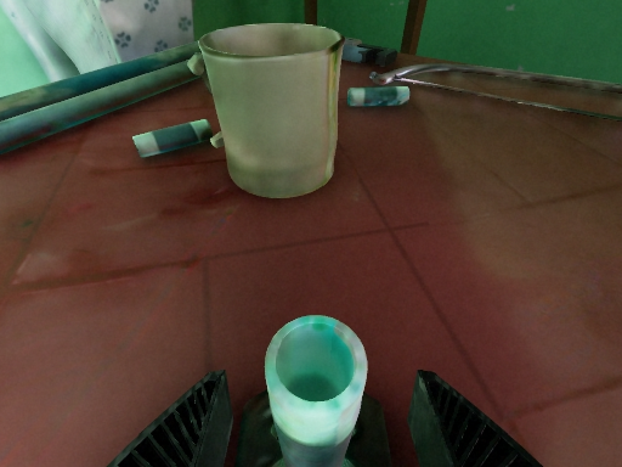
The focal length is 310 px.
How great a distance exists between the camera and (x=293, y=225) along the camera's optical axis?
0.225 m

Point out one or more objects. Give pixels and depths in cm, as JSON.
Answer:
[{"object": "long green pipe", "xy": [22, 133], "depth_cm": 29.7}, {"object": "short pipe", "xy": [154, 144], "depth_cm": 28.4}, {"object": "pipe nipple", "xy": [303, 393], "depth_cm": 9.0}, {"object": "large cylindrical container", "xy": [266, 89], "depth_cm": 19.2}, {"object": "hacksaw", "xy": [445, 67], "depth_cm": 47.2}]

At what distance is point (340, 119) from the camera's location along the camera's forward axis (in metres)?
0.355

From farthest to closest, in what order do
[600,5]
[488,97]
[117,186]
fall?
[600,5] → [488,97] → [117,186]

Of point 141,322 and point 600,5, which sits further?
point 600,5

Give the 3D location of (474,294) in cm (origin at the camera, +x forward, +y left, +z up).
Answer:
(18.2, -9.6, -3.6)

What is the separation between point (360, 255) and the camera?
0.204m

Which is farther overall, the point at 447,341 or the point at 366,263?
the point at 366,263

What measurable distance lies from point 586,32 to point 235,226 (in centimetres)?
194.0

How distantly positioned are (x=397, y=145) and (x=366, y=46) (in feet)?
0.993

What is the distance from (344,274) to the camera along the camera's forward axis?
193 mm

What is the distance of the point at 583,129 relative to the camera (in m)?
0.338

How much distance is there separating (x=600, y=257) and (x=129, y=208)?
33.3 centimetres

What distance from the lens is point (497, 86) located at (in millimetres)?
434

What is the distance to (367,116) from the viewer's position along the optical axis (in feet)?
1.189

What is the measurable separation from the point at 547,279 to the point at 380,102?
267mm

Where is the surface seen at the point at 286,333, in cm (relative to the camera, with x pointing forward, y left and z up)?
(6.3, 0.5, -2.0)

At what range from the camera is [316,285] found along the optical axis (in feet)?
0.612
